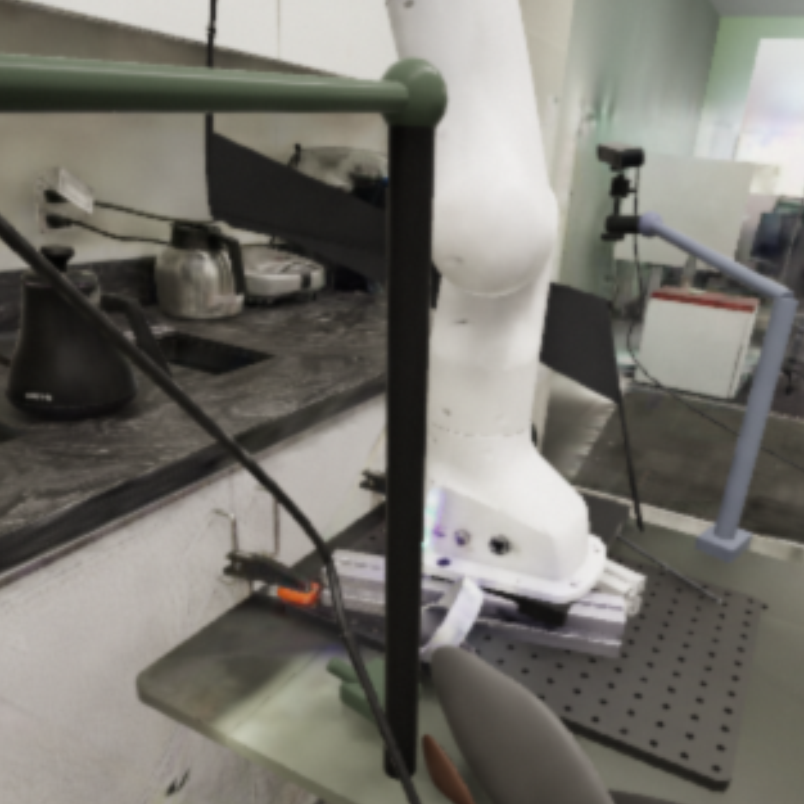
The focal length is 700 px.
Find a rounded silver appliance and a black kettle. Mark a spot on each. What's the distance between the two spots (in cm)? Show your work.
Rounded silver appliance: pixel (211, 273), depth ≈ 131.9 cm
Black kettle: pixel (98, 386), depth ≈ 85.2 cm
Difference across the image ≈ 25.8 cm
Depth difference = 131.9 - 85.2 = 46.7 cm
Total distance = √(difference across the image² + depth difference²) = √(25.8² + 46.7²) = 53.4 cm
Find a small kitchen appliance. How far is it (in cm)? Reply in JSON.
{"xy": [296, 286], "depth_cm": 149.0}
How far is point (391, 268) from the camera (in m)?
0.414
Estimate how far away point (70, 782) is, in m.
0.774
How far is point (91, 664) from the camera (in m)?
0.759
